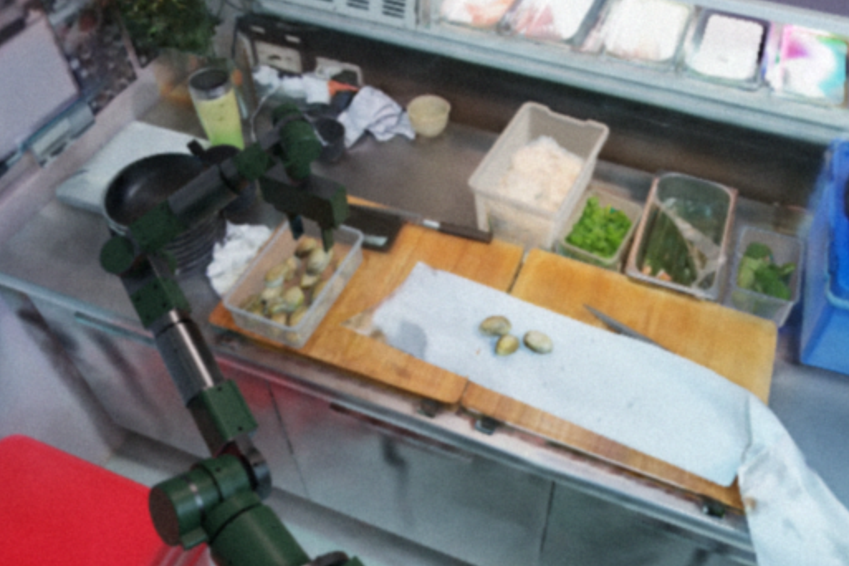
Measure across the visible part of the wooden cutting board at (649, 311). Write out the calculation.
True span: about 49.3 cm
Opposite edges: (526, 258), (772, 364)
Span in pixels = sqrt((772 - 526)^2 + (364 - 258)^2) = 268 px
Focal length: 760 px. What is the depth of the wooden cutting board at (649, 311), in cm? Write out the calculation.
Depth = focal length * true span / span in pixels = 760 * 49.3 / 268 = 139.8 cm
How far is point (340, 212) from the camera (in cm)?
130.4
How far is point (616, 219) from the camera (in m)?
1.588
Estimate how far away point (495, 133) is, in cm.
183.7
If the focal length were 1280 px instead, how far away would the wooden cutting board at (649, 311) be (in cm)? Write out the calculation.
Depth = focal length * true span / span in pixels = 1280 * 49.3 / 268 = 235.5 cm
